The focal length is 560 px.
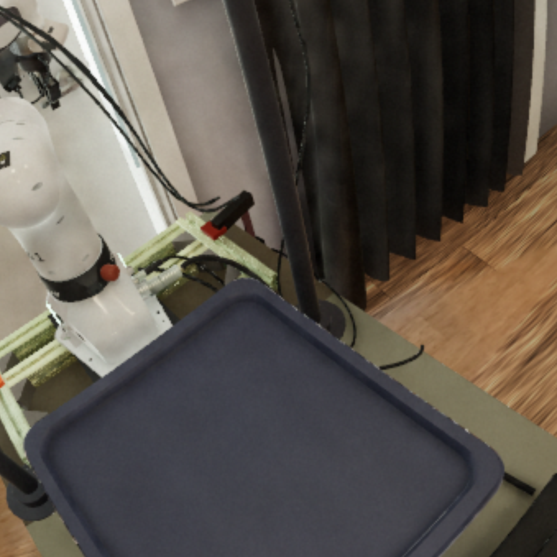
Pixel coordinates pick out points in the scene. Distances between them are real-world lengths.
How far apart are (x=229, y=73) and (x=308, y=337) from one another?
2.450 feet

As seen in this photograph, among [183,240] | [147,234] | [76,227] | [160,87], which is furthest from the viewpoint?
[147,234]

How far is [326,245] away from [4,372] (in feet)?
3.091

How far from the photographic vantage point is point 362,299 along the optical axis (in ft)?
5.585

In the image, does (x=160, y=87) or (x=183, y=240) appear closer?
(x=183, y=240)

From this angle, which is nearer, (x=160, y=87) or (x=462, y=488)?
(x=462, y=488)

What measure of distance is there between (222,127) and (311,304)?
609mm

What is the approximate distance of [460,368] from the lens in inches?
62.80

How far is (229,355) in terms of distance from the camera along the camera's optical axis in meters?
0.685

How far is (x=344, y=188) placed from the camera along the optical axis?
135.1 cm

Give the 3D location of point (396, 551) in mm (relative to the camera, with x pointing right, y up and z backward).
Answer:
(120, -267, -498)

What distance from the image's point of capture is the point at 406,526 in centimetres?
51.3

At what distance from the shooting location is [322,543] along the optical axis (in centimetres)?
51.7

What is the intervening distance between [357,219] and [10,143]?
1011mm

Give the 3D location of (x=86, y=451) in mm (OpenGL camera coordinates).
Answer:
(-218, -213, -621)

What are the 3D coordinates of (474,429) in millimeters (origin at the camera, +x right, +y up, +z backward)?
(268, -213, -723)

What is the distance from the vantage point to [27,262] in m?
1.382

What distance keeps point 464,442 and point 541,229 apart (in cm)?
155.8

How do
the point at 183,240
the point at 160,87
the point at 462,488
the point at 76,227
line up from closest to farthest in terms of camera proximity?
the point at 462,488
the point at 76,227
the point at 183,240
the point at 160,87

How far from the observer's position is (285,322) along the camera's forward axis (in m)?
0.699

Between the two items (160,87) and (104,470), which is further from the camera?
(160,87)

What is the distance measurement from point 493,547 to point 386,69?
1149mm

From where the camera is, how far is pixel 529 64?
5.500ft
